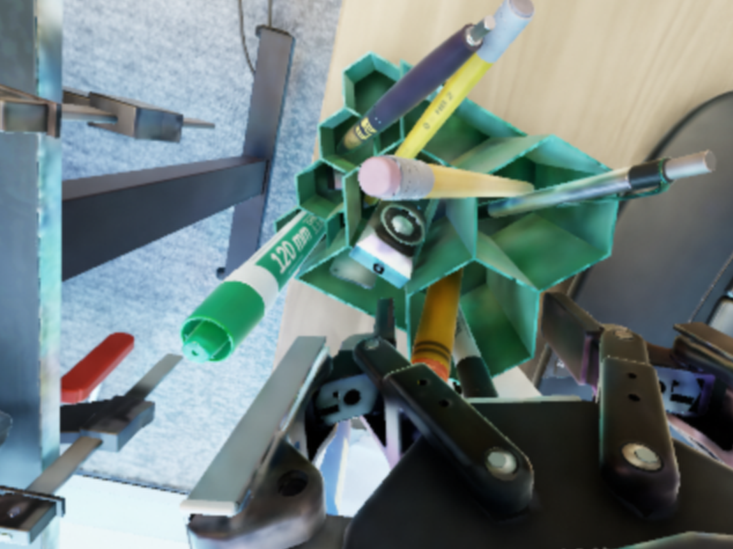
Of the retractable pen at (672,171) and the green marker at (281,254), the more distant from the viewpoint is the green marker.
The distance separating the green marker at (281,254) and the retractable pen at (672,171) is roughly 138mm.
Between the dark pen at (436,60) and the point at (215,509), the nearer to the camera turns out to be the point at (215,509).
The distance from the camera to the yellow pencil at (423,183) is 72mm.
